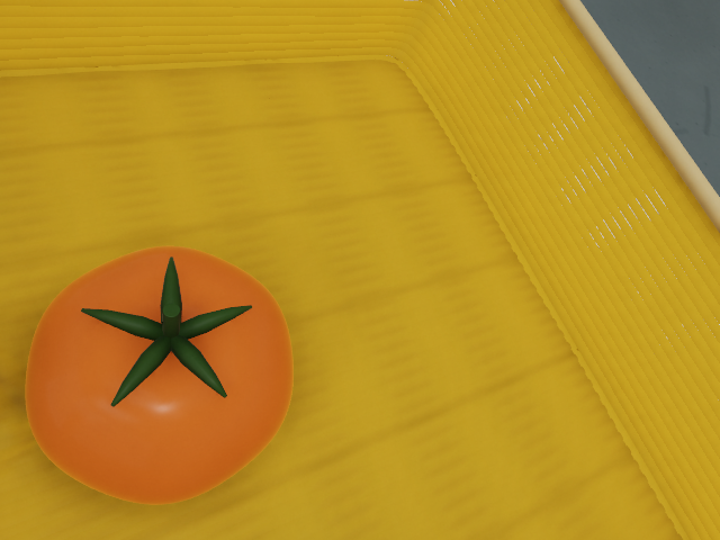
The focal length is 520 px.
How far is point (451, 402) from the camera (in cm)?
18.7
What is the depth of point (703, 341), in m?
0.190
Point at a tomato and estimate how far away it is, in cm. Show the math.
Location: (106, 357)
Edge pixels: (35, 333), (285, 416)
Size in pixels = √((285 - 35)² + (416 - 333)²) = 263 px
True size ≈ 6.0 cm
Distance = focal length · true size / size in pixels = 520 · 6.0 / 263 = 11.9 cm
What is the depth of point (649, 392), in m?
0.199
